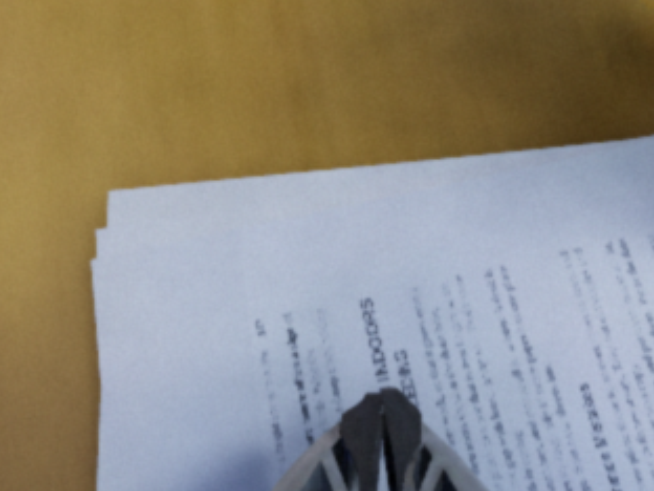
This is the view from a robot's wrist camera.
the spot at pixel x=569, y=166 distance to camera: 18.9 centimetres
the spot at pixel x=382, y=162 range from camera: 19.7 centimetres
depth of the spot at pixel x=334, y=32: 21.3 centimetres
the spot at pixel x=619, y=118 depth from viewpoint: 19.5 centimetres
